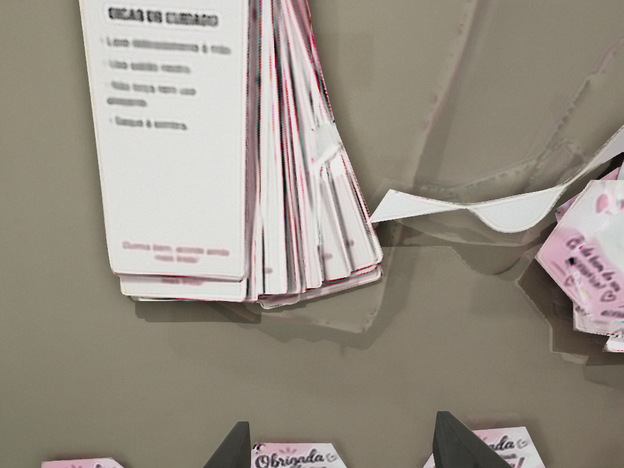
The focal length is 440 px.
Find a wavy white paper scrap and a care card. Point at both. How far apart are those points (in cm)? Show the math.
Wavy white paper scrap: at (507, 214), depth: about 13.0 cm
Care card: at (158, 222), depth: about 13.4 cm
Difference across the image: about 10.4 cm
Depth difference = 13.4 - 13.0 = 0.4 cm
Distance = sqrt(difference across the image^2 + depth difference^2) = sqrt(10.4^2 + 0.4^2) = 10.4 cm
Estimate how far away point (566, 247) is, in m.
0.14
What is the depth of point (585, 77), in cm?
12.6
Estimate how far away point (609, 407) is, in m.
0.17
